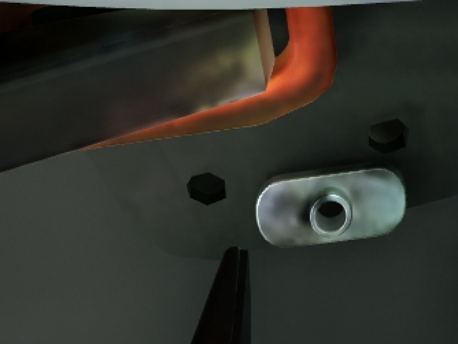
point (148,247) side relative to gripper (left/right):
left
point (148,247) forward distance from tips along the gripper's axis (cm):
2
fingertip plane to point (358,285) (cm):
2
